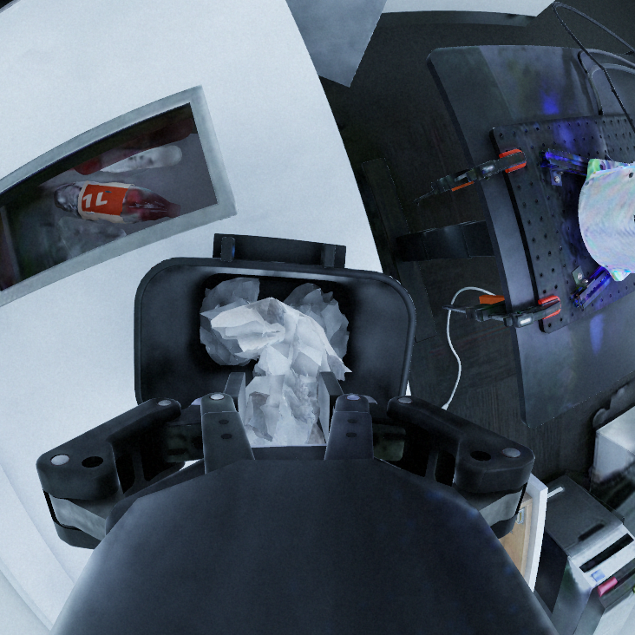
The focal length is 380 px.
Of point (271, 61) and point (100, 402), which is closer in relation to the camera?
point (271, 61)

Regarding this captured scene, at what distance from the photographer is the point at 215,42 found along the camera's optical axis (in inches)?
13.99

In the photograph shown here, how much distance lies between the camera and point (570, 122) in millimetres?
459

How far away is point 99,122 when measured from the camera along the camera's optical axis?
1.157 ft

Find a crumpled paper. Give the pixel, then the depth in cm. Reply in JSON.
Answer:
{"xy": [303, 343], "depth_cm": 17.6}

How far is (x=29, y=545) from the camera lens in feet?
1.245

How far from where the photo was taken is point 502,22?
45.93 inches

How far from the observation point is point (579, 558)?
0.974 meters

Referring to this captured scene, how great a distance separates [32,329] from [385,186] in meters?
1.062

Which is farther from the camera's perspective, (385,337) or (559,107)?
(559,107)

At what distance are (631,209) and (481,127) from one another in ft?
0.767

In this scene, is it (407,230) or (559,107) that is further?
(407,230)

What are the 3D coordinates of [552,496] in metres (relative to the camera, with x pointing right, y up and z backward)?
(1.082, -0.780, -1.351)

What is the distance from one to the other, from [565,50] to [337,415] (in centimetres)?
75.3

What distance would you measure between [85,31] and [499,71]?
588mm

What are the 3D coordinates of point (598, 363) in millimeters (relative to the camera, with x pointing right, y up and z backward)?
(493, -73, -531)

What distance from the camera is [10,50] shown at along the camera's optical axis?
312mm

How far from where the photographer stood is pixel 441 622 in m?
0.022
